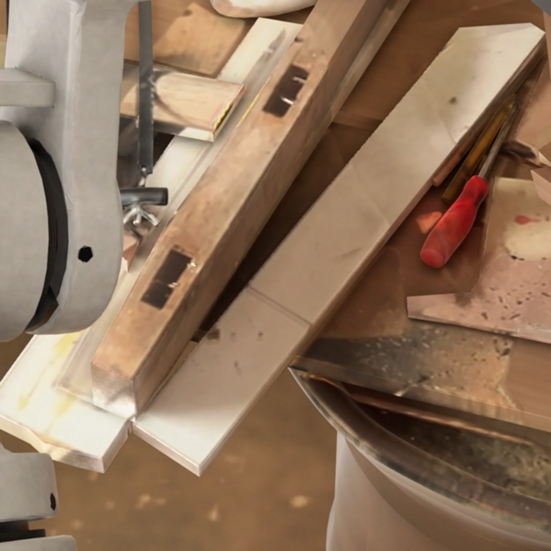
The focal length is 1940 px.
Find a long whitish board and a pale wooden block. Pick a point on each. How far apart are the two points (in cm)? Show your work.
Long whitish board: at (405, 145), depth ≈ 139.4 cm
Pale wooden block: at (181, 101), depth ≈ 139.4 cm
Offset in the image plane ≈ 16.4 cm
Depth offset = 139.4 − 139.4 = 0.0 cm
Total distance = √(offset in the image plane² + depth offset²) = √(16.4² + 0.0²) = 16.4 cm
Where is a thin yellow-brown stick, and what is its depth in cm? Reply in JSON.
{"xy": [462, 181], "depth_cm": 138.8}
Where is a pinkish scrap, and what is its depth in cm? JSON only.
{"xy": [509, 289], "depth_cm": 133.3}
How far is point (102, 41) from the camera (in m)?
0.733
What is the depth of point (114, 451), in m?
1.269
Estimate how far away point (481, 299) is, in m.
1.327
